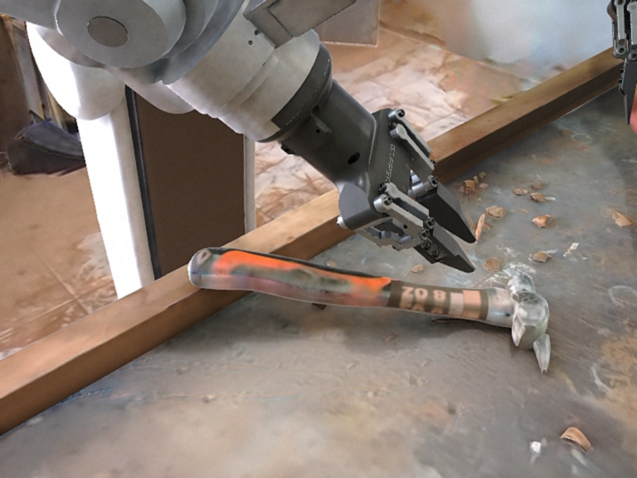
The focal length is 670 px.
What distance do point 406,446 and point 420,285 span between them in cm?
13.5

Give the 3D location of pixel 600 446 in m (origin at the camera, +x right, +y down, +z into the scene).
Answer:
(0.190, 0.140, 0.453)

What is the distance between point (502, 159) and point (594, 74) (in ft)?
0.666

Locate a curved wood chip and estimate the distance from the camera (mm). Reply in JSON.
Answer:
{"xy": [575, 434], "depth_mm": 456}

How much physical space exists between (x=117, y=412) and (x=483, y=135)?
18.61 inches

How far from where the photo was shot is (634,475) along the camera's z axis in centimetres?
43.5

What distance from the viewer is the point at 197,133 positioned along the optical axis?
2.791ft

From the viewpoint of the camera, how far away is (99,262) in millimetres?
1909

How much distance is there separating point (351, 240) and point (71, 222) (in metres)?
1.632

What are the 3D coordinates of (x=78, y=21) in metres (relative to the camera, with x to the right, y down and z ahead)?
(-0.113, -0.102, 0.317)

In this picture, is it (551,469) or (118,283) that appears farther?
(118,283)

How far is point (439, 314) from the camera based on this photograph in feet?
1.766

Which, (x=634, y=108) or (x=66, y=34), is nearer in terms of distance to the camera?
(x=66, y=34)

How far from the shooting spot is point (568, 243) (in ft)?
2.071

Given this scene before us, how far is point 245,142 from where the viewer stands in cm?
93.9

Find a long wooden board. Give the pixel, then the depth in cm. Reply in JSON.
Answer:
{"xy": [160, 310], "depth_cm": 53.7}

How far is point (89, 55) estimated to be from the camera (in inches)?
13.28

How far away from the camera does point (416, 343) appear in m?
0.539

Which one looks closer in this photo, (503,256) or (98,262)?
(503,256)
